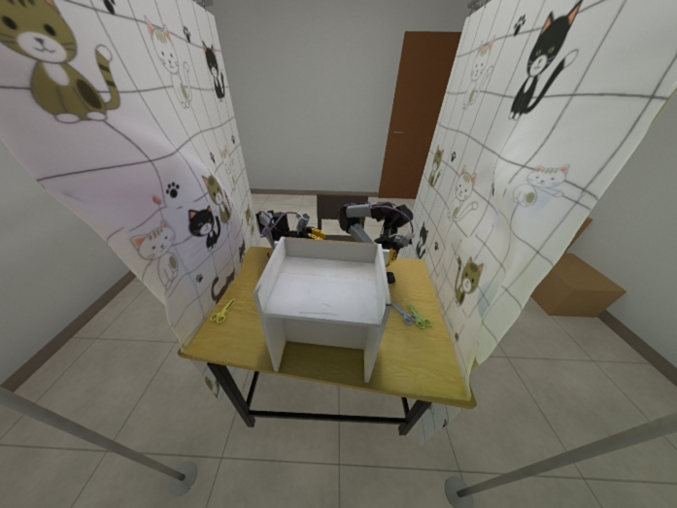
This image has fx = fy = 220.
<question>Report the depth difference of point 222,316 with respect to point 338,266. Report lengths in cm. Tell me briefly.</question>
<answer>The distance from the camera to point 222,316 exceeds that to point 338,266 by 19.0 cm.</answer>
<question>What's the depth to point 378,328? Report lengths in cm. Tell me briefly.</question>
<answer>The distance between the lens and point 378,328 is 56.2 cm.</answer>
<question>Can you tell how far point 276,268 is from the camera? Report lengths in cm. Tell me briefly.</question>
<answer>From where the picture was taken, point 276,268 is about 62.5 cm away.</answer>
<question>How far does the camera sit from point 326,326? Report lengths in cm. Tell me briefly.</question>
<answer>The distance from the camera to point 326,326 is 74.4 cm.</answer>
<question>Depth to point 321,329, please. Report lengths in cm. Tell me briefly.</question>
<answer>Point 321,329 has a depth from the camera of 75.7 cm.</answer>
